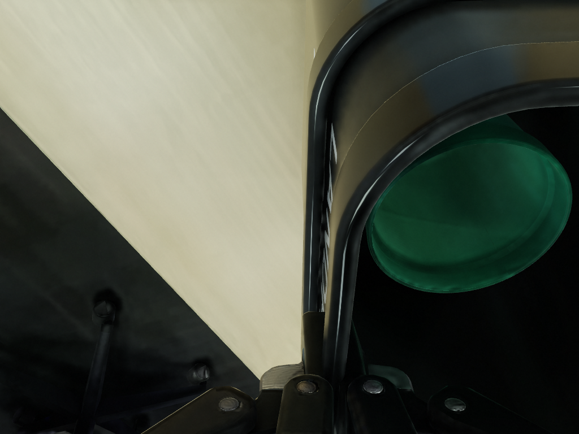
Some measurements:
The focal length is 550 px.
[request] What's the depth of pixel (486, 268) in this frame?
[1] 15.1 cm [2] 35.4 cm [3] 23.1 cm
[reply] [3]
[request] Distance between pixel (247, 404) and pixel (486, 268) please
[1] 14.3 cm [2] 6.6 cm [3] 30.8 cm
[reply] [1]
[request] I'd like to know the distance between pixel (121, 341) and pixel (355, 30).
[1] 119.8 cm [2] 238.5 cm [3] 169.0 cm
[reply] [3]
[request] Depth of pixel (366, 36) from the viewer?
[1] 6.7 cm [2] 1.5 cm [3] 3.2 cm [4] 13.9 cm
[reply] [4]
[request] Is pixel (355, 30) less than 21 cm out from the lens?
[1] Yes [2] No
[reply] [1]
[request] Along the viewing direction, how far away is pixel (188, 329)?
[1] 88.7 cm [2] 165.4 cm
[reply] [2]
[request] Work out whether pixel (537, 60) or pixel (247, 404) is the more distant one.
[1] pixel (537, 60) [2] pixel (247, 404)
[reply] [2]
